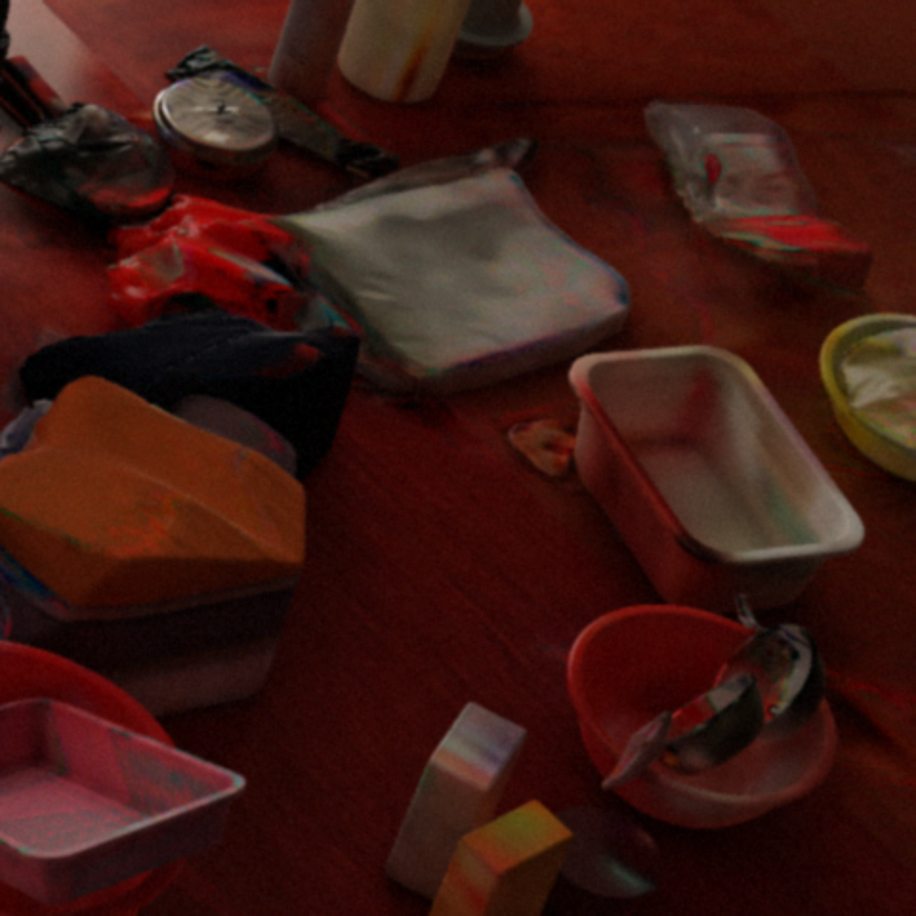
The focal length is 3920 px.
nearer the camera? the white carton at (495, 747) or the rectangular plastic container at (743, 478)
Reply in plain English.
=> The white carton.
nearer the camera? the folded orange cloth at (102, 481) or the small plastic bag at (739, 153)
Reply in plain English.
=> The folded orange cloth.
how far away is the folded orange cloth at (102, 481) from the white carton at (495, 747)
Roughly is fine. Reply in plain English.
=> Roughly 0.4 meters in a straight line.
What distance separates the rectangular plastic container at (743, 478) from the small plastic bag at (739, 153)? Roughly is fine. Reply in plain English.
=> It's about 0.5 meters.
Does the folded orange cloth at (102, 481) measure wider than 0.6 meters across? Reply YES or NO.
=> NO
